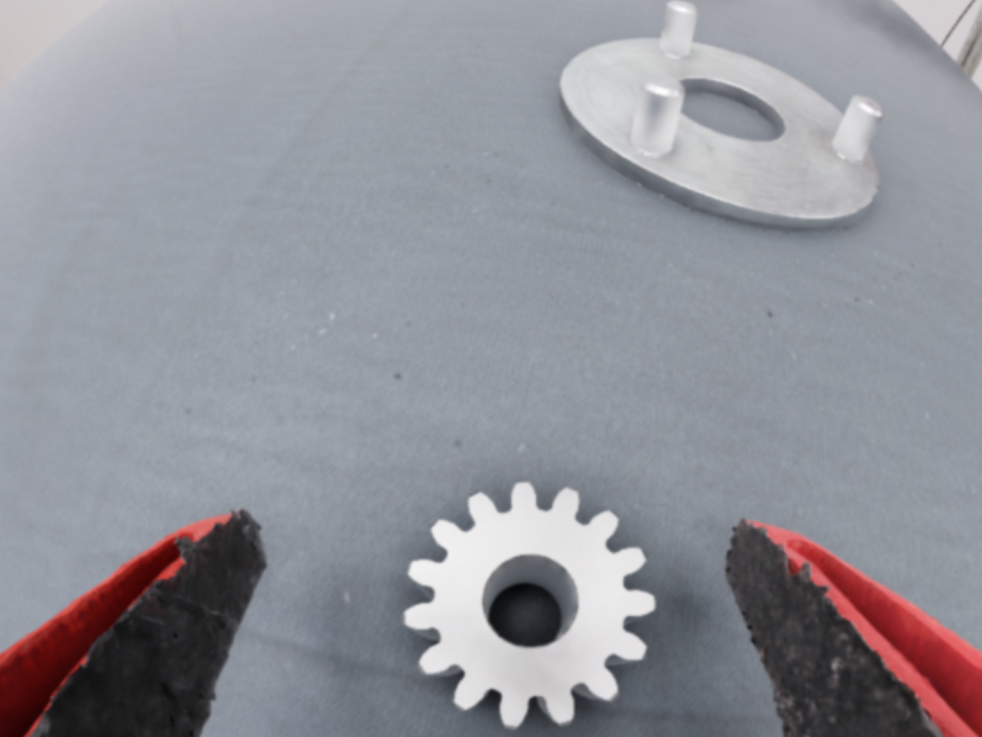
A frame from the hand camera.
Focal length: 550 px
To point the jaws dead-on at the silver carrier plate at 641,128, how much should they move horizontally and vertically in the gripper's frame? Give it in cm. right 4.7 cm; up 8.6 cm
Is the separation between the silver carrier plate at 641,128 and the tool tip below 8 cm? no
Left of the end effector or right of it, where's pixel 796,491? right
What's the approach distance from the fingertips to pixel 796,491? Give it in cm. around 4.3 cm
